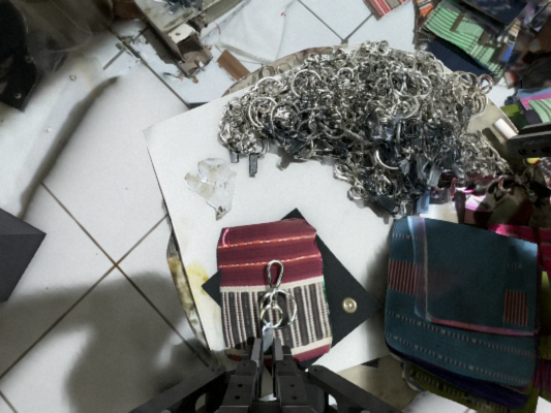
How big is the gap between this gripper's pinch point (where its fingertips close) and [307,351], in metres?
0.043

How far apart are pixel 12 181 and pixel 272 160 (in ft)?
1.807

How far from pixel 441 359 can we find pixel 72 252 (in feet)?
1.886

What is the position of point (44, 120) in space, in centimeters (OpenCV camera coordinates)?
(-45.4, -17.0, 48.1)

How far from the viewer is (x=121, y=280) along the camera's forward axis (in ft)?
1.491

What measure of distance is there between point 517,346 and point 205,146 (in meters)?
0.310

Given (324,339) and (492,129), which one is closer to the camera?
(324,339)

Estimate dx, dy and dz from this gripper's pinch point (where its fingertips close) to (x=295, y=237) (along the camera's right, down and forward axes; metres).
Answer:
(0.023, -0.083, 0.039)

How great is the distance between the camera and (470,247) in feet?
0.688

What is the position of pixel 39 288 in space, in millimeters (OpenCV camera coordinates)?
(-439, 153, 455)

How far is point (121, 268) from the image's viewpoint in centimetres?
45.6

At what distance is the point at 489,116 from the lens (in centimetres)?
26.3

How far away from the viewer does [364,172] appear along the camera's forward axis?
0.793 feet

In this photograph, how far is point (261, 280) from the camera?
21.4cm

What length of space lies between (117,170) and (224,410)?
49.0cm

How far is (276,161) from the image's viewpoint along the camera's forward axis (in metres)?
0.253

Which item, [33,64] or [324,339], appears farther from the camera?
[33,64]

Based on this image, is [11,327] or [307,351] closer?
[307,351]

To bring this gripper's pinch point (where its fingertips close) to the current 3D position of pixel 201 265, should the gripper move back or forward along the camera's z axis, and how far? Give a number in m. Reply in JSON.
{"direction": "forward", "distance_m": 0.056}

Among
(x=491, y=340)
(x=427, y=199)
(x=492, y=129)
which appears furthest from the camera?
(x=492, y=129)

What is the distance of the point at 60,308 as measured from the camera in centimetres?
45.1

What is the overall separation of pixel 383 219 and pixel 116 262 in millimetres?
462

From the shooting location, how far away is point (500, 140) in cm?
26.1

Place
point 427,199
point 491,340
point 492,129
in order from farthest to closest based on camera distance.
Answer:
point 492,129, point 427,199, point 491,340

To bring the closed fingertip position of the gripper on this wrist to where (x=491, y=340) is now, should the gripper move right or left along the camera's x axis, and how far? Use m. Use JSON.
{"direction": "right", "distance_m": 0.168}

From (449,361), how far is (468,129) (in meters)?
0.220

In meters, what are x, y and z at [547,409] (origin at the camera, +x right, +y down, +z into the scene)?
(0.456, 0.342, 0.429)
